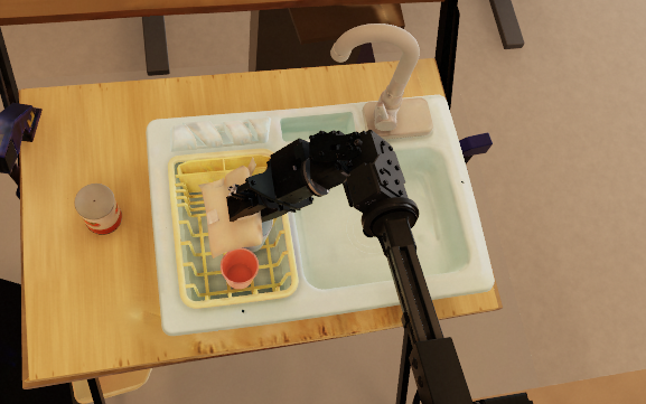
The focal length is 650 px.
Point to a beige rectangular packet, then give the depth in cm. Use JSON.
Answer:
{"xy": [215, 199], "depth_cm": 70.2}

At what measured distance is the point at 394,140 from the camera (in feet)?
2.706

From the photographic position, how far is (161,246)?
29.00 inches

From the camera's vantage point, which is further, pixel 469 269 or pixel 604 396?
pixel 604 396

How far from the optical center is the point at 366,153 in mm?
577

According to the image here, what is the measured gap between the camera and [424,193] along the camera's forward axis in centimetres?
86.8

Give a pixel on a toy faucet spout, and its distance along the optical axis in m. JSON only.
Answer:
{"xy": [348, 40], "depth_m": 0.672}

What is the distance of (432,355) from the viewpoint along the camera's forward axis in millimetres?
467

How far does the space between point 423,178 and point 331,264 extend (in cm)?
17.7

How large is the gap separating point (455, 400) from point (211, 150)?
0.455 metres

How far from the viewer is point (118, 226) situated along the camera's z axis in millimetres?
822

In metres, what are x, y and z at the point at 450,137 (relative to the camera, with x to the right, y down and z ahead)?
(0.165, -0.084, 0.837)

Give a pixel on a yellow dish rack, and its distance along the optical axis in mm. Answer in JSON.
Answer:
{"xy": [192, 166], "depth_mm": 778}

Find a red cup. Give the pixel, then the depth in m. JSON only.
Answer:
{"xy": [241, 266], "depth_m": 0.783}

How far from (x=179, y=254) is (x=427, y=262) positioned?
31.4 cm

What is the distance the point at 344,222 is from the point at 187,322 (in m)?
0.243

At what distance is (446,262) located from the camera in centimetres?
83.5

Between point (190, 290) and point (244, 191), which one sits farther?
point (190, 290)

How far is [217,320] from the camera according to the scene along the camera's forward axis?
71.5 cm

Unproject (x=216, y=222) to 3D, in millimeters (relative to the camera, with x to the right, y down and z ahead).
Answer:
(-114, 22, 695)

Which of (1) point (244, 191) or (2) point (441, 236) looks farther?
(2) point (441, 236)
